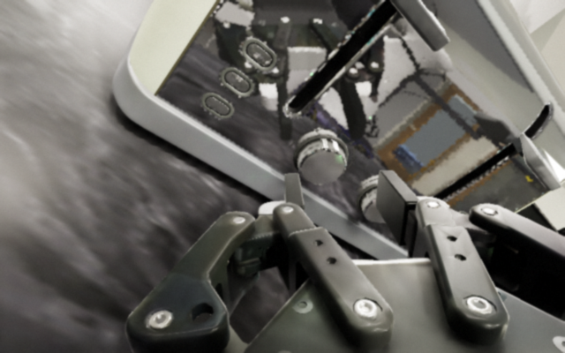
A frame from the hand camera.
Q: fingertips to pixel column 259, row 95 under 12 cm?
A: yep
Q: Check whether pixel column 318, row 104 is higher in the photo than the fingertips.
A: yep
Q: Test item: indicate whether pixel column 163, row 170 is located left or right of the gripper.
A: left
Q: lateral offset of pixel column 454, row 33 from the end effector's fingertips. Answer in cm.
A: 5.1 cm to the right
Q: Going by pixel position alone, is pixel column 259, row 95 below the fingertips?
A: nope
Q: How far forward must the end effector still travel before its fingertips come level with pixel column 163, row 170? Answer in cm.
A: roughly 0.9 cm
